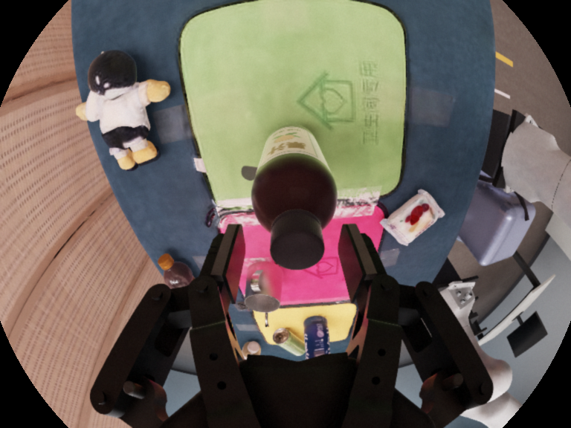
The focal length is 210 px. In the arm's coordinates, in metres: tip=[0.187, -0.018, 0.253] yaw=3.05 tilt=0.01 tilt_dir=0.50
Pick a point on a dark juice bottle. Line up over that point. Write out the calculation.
Dark juice bottle: at (300, 156)
Where the gripper would land: (289, 144)
Error right in the picture ≈ 0.006 m
Error up in the picture ≈ 0.028 m (as if seen from straight overhead; perspective puts the point's pixel below the landing spot)
Picture right, in the arm's axes = (cos(yaw), sin(yaw)) = (cos(3.05), sin(3.05)) = (-0.996, 0.091)
Picture up, in the arm's axes = (-sin(yaw), cos(yaw)) = (-0.091, -0.996)
Move = error right × picture right + error up × picture up = 0.006 × (-0.996, 0.091) + 0.028 × (-0.091, -0.996) = (-0.009, -0.027) m
Target = tip + move = (0.187, -0.018) + (-0.009, -0.027) = (0.178, -0.045) m
Length of the move = √((-0.009)² + (-0.027)²) = 0.028 m
Already lined up (within 0.02 m)? 0.028 ≥ 0.02, so no
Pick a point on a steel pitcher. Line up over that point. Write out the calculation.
Steel pitcher: at (262, 273)
Where the gripper would land: (289, 144)
Error right in the picture ≈ -0.047 m
Error up in the picture ≈ -0.221 m
Picture right, in the arm's axes = (cos(yaw), sin(yaw)) = (cos(3.05), sin(3.05)) = (-0.996, 0.091)
Picture up, in the arm's axes = (-sin(yaw), cos(yaw)) = (-0.091, -0.996)
Move = error right × picture right + error up × picture up = -0.047 × (-0.996, 0.091) + (-0.221) × (-0.091, -0.996) = (0.067, 0.216) m
Target = tip + move = (0.187, -0.018) + (0.067, 0.216) = (0.254, 0.198) m
Length of the move = √(0.067² + 0.216²) = 0.226 m
Already lined up (within 0.02 m)? 0.226 ≥ 0.02, so no
